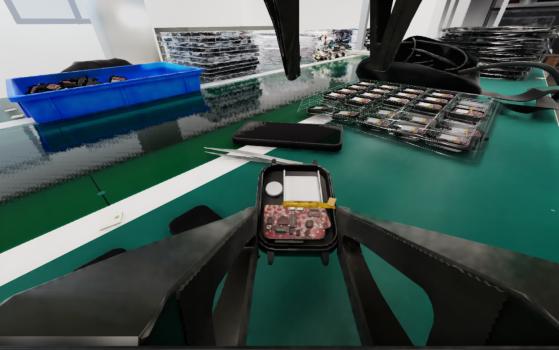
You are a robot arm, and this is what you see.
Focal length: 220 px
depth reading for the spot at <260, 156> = 28 cm
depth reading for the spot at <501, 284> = 3 cm
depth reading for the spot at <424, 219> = 20 cm
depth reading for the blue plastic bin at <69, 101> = 43 cm
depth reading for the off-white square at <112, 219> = 20 cm
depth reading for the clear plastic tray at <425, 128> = 30 cm
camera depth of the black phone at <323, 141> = 31 cm
